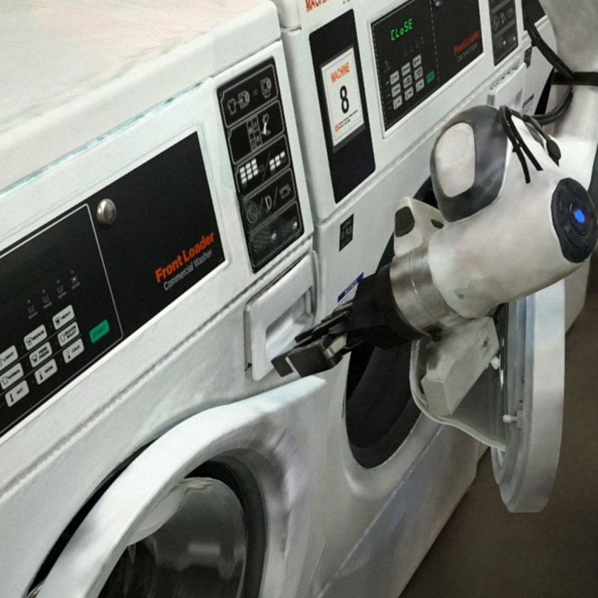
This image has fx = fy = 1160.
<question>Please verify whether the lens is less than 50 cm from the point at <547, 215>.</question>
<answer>No.</answer>
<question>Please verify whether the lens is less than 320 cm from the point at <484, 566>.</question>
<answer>Yes.</answer>
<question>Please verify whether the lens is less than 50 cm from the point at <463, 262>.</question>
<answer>No.</answer>
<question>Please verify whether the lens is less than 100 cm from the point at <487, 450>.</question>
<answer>No.</answer>
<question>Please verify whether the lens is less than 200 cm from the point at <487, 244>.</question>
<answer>Yes.</answer>
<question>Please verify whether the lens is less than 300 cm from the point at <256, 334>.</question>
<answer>Yes.</answer>
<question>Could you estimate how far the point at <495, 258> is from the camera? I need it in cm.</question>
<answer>97.4 cm.</answer>
